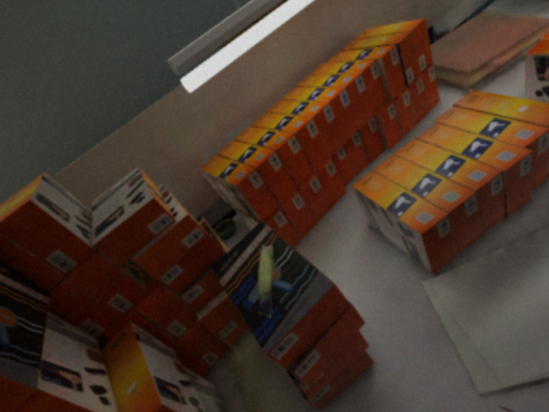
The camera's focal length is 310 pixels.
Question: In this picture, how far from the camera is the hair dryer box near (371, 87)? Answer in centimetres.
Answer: 73.3 centimetres

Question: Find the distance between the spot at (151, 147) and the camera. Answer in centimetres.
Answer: 78.0 centimetres

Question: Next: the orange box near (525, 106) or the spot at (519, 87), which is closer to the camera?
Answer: The orange box near (525, 106)

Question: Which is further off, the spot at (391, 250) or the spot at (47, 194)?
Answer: The spot at (391, 250)

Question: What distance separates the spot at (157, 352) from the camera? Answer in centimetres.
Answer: 47.9 centimetres

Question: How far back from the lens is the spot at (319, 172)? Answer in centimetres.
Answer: 71.4 centimetres

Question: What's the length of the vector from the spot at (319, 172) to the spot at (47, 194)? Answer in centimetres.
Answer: 51.5 centimetres

